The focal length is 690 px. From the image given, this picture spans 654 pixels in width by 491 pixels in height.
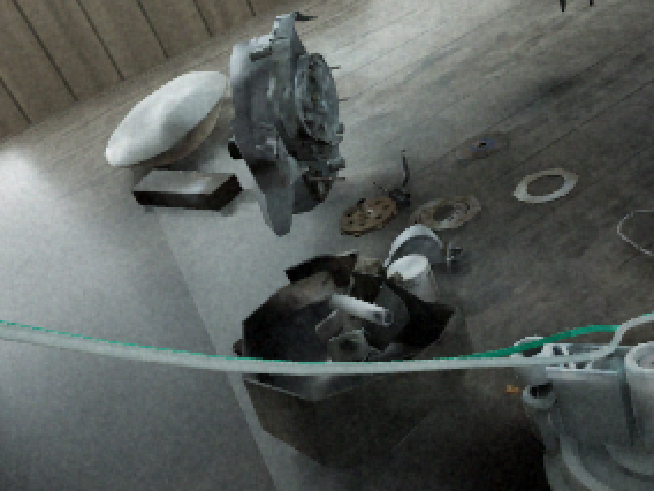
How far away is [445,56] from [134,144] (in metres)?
0.784

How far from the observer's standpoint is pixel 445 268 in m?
0.991

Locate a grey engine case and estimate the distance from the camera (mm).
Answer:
(609, 429), 536 mm

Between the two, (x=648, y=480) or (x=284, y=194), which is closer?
(x=648, y=480)

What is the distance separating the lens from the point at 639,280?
0.810 metres

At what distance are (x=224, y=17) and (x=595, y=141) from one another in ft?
7.317

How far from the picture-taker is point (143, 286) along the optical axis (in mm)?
1320

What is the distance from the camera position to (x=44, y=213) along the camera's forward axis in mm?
1920

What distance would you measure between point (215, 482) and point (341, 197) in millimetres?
657

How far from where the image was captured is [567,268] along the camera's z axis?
882mm

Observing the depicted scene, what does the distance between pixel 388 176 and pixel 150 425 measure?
2.089 feet

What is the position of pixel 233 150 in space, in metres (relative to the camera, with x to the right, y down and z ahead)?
(-0.191, -0.192, 1.547)

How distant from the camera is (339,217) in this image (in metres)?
1.253

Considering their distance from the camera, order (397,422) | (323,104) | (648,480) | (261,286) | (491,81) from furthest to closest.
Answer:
1. (491,81)
2. (323,104)
3. (261,286)
4. (397,422)
5. (648,480)

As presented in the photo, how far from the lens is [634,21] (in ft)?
4.914

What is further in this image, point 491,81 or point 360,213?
point 491,81

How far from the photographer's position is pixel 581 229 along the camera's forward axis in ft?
3.094

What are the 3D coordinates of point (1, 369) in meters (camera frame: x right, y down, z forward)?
(-0.567, 0.225, 1.258)
